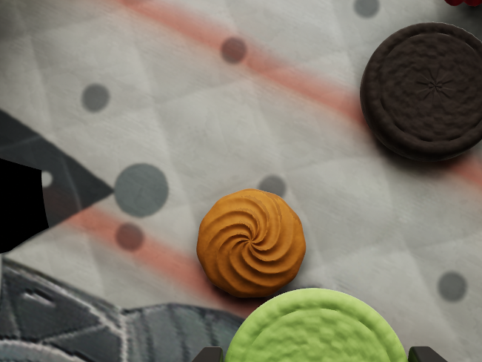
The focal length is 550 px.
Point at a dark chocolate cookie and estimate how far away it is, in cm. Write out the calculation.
Pixel: (444, 95)
Edges: (380, 142), (481, 41)
Span in pixels = √((481 - 380)² + (142 - 41)²) = 143 px
Actual span ≈ 4.3 cm
Depth = focal length × actual span / span in pixels = 550 × 4.3 / 143 = 16.5 cm
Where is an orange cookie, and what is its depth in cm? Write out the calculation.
Pixel: (249, 239)
Edges: (227, 195), (275, 292)
Span in pixels = √((275 - 227)² + (292 - 195)²) = 108 px
Actual span ≈ 3.2 cm
Depth = focal length × actual span / span in pixels = 550 × 3.2 / 108 = 16.3 cm
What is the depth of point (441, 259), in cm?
17.1
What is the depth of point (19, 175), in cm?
1.7
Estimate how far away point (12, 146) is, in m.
0.174
